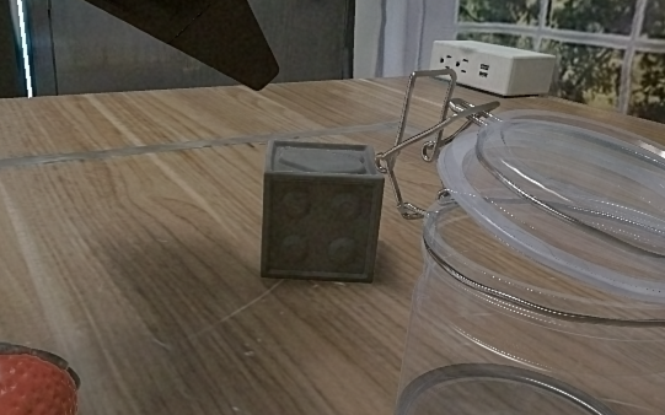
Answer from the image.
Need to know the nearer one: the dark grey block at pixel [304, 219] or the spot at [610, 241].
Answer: spot at [610, 241]
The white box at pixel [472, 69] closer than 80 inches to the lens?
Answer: yes
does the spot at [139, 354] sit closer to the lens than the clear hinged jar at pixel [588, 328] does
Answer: no
